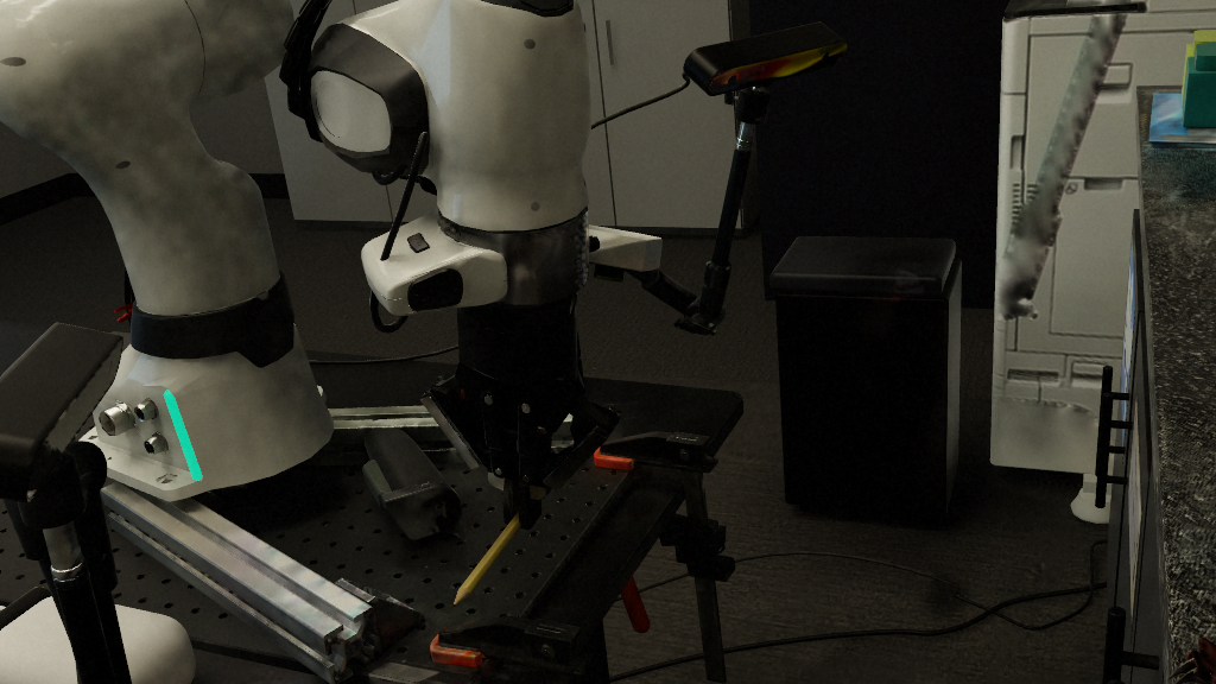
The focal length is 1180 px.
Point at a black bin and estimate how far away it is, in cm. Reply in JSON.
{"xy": [884, 393], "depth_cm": 215.2}
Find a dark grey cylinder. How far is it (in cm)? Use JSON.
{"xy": [416, 493], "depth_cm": 89.4}
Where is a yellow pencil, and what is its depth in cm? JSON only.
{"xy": [513, 525], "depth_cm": 78.2}
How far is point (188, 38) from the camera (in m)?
0.82
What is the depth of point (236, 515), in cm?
98.6
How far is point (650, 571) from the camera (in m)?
2.21
